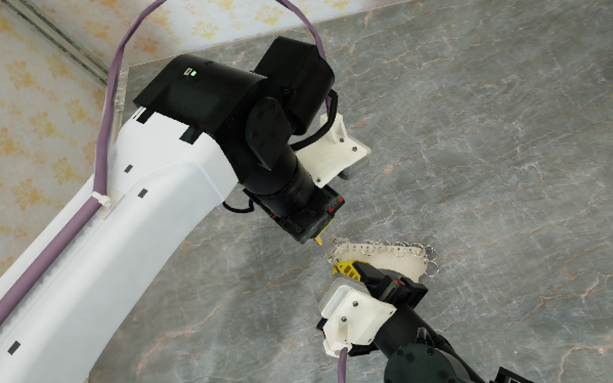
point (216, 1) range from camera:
0.673 m
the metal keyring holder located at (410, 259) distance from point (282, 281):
0.201 m
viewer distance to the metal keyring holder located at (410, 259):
0.509 m
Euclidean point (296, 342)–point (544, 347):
0.333 m
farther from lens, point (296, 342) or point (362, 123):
point (362, 123)
